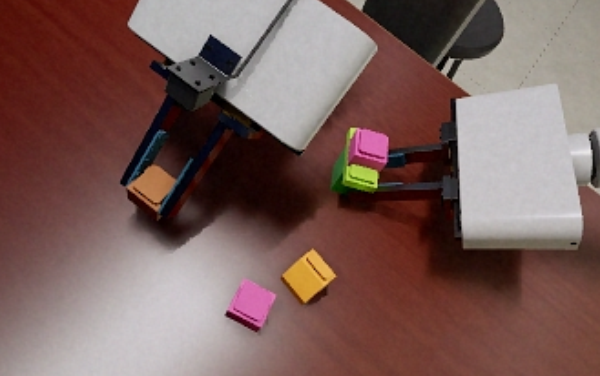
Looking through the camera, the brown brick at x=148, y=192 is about 13.8 in away.
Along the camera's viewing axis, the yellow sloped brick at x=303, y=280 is 15.8 in out.
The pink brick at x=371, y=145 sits 16.9 in from the camera.
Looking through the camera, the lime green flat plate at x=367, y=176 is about 17.2 in away.
